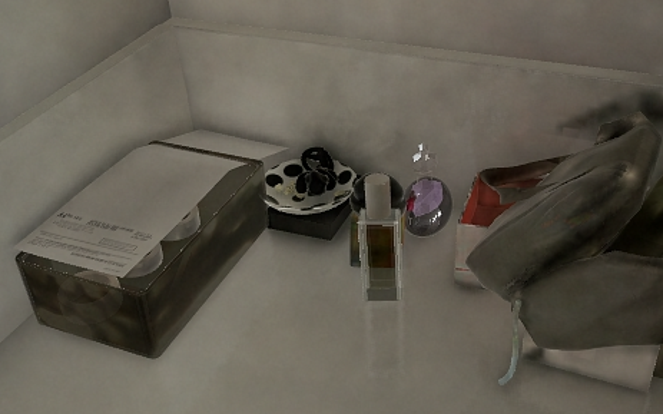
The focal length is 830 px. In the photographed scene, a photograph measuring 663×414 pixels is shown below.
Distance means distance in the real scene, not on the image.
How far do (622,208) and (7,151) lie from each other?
464 millimetres

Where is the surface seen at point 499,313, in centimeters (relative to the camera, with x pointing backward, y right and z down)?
(-67.9, 13.8, 8.7)

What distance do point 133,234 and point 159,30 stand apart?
248 mm

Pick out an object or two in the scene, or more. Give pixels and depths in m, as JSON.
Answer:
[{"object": "small purple bottle", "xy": [420, 204], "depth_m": 0.758}, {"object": "white printed label", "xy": [145, 212], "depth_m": 0.703}, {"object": "clear rectangular bottle", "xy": [378, 272], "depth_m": 0.682}, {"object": "grey bag", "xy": [597, 305], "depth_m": 0.533}]

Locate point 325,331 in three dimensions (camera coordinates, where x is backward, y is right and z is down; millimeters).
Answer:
(-675, -5, 102)

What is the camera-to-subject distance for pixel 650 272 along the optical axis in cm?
51.8

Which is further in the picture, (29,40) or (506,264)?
(29,40)

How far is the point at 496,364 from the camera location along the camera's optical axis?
2.068 ft

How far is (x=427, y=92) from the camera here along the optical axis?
75.7 centimetres

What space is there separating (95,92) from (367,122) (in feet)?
0.821

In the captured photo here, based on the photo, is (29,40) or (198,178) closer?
(29,40)

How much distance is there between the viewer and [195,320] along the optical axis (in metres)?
0.699

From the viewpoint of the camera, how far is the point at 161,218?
27.34 inches

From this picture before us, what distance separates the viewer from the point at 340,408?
0.604 meters

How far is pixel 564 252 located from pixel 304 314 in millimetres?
244

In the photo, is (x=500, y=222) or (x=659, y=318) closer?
(x=659, y=318)

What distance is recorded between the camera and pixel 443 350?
0.647 meters

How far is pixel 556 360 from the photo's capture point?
619mm
